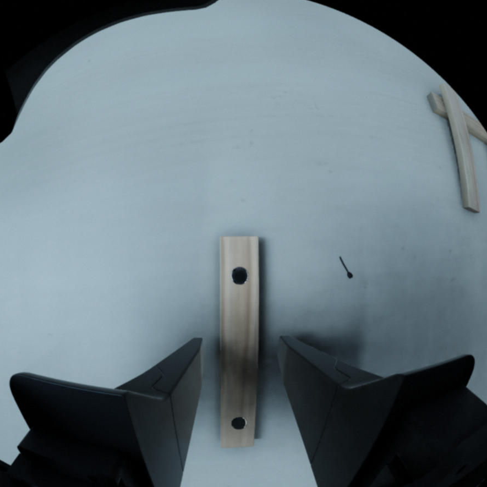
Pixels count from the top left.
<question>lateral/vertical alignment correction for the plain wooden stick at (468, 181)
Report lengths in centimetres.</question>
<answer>right by 17.0 cm, then up by 9.7 cm</answer>
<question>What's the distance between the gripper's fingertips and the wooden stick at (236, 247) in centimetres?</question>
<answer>about 4.5 cm</answer>
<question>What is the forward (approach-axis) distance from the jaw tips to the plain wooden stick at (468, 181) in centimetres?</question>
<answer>about 2.1 cm</answer>
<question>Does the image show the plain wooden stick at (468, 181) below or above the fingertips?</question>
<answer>above</answer>
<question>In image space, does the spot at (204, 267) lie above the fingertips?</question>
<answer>yes</answer>
